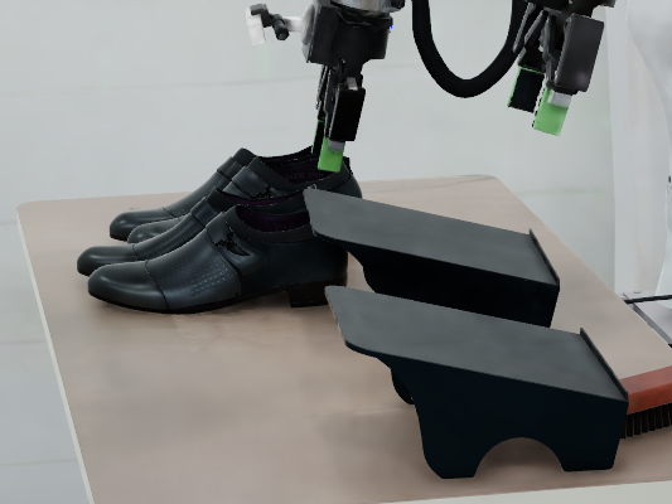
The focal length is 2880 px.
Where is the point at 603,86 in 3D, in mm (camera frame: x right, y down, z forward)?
(435, -270, 4690)

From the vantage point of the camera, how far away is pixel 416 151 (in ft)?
15.298

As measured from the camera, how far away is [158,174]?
15.076 ft

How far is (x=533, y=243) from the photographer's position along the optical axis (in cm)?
302.2

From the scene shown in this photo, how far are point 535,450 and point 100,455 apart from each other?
386mm

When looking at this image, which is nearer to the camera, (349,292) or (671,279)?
(349,292)

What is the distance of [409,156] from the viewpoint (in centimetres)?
466.3

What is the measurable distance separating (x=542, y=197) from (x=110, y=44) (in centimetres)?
75.5

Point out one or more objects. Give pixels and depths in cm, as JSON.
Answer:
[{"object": "shoe brush", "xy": [663, 406], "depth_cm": 259.7}, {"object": "black stand", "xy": [556, 382], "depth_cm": 248.5}]

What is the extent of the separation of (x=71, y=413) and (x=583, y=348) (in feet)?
1.574

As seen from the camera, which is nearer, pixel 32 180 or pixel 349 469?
pixel 349 469

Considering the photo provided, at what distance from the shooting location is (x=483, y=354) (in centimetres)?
252.1

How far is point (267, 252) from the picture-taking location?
3.006 m

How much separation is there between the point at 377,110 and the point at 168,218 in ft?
4.575

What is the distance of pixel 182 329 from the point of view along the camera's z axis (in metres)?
2.959

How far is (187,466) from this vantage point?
8.292 feet

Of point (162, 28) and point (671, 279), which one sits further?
point (162, 28)

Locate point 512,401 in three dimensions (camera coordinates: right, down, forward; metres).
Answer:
(0.151, 0.128, 2.468)
